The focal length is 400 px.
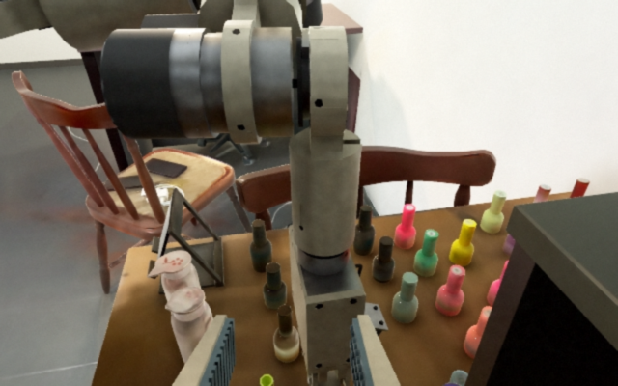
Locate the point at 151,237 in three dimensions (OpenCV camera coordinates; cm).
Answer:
(-47.0, 13.4, 119.5)

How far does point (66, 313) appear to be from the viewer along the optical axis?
57.65 inches

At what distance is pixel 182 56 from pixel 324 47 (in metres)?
0.07

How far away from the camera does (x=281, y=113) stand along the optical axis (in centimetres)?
19.8

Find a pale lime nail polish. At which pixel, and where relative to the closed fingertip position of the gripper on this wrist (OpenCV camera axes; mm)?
[489,220], offset (285, -15, 463)

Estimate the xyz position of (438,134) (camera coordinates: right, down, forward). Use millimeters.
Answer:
(396, -178, 1225)

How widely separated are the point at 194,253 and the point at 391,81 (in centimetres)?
125.3

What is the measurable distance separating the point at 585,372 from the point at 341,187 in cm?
19.9

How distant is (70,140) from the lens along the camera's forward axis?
103.0cm

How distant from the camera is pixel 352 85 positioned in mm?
2050

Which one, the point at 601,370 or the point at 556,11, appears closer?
the point at 601,370

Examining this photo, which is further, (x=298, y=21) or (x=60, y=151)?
(x=60, y=151)

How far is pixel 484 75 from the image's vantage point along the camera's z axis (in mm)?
974

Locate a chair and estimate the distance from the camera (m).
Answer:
(196, 189), 1.340 m

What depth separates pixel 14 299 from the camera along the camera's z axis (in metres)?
1.52

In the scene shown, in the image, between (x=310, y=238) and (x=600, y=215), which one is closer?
(x=600, y=215)

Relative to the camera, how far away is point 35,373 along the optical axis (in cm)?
127.0

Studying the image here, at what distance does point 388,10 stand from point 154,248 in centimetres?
132.6

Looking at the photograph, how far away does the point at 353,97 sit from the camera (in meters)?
2.04

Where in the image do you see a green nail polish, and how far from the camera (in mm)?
[430, 265], 545 mm
